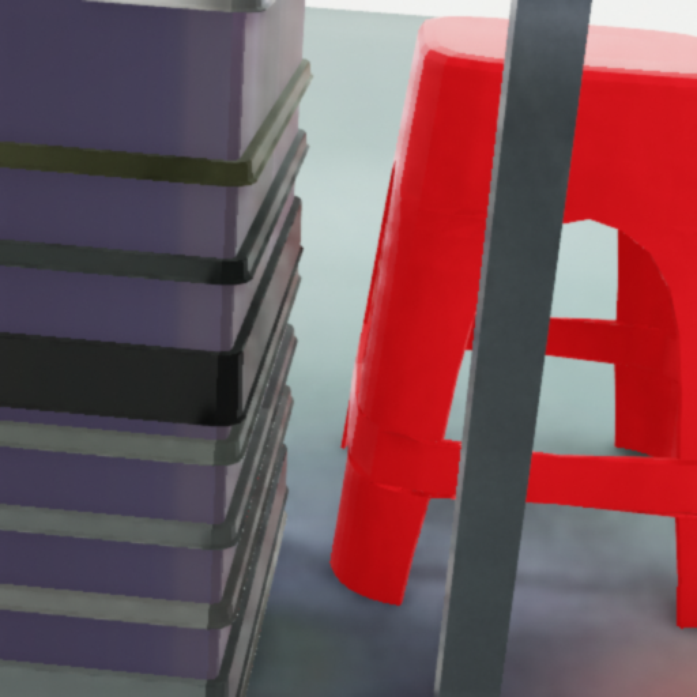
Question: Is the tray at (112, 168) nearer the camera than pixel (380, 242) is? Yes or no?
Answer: Yes.

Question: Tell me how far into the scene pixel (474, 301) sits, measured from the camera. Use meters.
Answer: From the lens, pixel (474, 301) is about 1.030 m away.

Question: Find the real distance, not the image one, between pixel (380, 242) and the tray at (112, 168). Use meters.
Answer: Going straight from pixel (380, 242) to the tray at (112, 168) covers 0.563 m.

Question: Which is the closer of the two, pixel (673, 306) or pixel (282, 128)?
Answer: Of pixel (282, 128) and pixel (673, 306), the one nearer the lens is pixel (282, 128).

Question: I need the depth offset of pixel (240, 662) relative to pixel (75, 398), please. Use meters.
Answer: Taking pixel (75, 398) as the reference, pixel (240, 662) is farther away by 0.137 m.

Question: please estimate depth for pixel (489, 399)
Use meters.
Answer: In camera coordinates, pixel (489, 399) has a depth of 0.847 m.

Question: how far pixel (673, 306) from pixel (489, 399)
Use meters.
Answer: The distance separating pixel (673, 306) and pixel (489, 399) is roughly 0.249 m.

